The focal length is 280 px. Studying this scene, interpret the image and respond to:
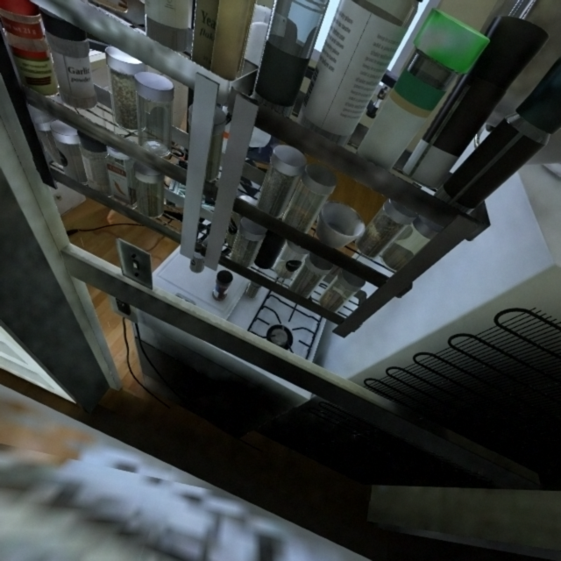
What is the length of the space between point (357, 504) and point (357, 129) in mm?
1947

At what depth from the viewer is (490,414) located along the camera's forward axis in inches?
25.57

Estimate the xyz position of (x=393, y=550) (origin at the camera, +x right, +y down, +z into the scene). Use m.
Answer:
(0.611, 1.461, 1.532)

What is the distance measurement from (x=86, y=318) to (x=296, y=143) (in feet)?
2.93

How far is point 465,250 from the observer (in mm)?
551

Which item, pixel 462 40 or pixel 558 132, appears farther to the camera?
pixel 558 132

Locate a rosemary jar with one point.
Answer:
(152, 118)

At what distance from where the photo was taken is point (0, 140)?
0.44 metres

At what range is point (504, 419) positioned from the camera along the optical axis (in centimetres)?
65.0

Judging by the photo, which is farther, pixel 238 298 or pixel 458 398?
pixel 238 298

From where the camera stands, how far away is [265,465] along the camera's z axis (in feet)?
5.13

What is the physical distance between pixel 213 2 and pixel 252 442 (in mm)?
1788

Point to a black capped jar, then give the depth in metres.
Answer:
(77,58), 0.362 metres

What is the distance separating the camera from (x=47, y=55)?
37.0 centimetres

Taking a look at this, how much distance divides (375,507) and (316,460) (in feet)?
1.28

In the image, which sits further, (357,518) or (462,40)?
(357,518)

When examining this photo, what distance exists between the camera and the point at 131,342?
169.9 centimetres

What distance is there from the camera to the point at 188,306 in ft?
2.14

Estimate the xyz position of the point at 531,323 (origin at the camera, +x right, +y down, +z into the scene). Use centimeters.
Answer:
(38.8, 6.6, 43.6)
